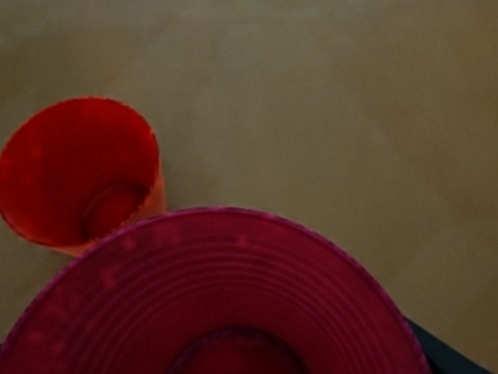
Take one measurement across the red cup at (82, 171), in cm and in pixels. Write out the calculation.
Physical size ≈ 7.7 cm
Edge pixels: (0, 212), (154, 136)
Apparent size = sqrt((154 - 0)^2 + (212 - 136)^2) = 172 px
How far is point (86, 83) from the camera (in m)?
0.352
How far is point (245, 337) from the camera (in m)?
0.160
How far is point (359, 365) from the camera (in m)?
0.110
